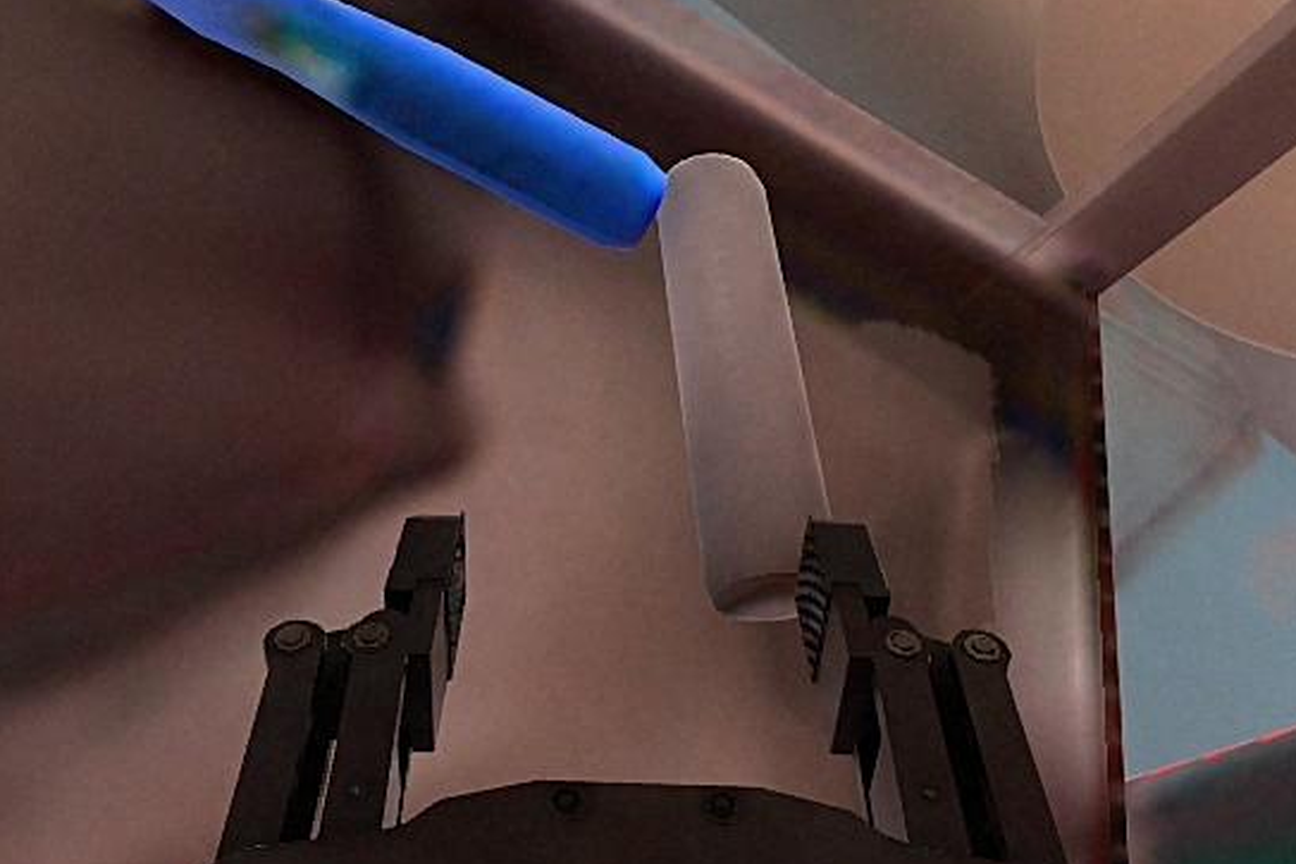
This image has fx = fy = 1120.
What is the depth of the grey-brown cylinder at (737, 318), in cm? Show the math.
Physical span ≈ 13.3 cm
Opposite edges: (716, 155), (776, 620)
Span in pixels = √((776 - 716)² + (620 - 155)²) = 469 px
Distance from the camera = focal length · physical span / span in pixels = 1120 · 13.3 / 469 = 31.8 cm
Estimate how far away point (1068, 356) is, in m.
0.352
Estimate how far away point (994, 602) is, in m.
0.324
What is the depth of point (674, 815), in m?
0.118
